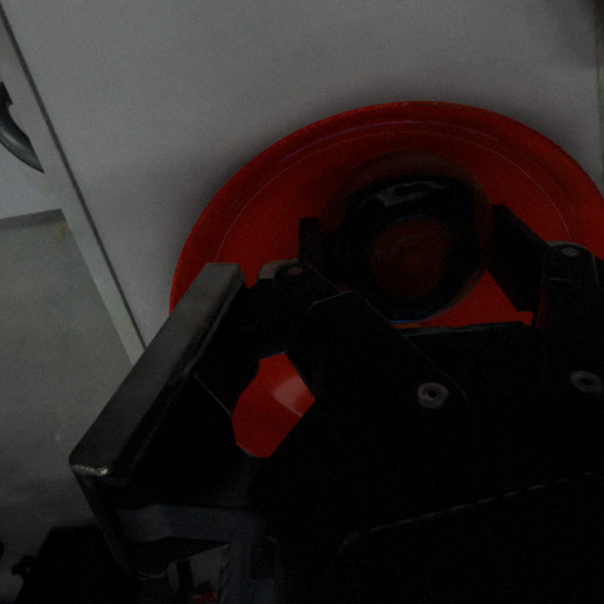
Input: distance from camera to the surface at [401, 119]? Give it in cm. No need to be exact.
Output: 16 cm.
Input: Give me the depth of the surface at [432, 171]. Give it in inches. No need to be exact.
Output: 5 in.
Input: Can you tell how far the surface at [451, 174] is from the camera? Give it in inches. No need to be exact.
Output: 5 in.
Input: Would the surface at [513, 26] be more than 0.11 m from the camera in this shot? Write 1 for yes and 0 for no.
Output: 1
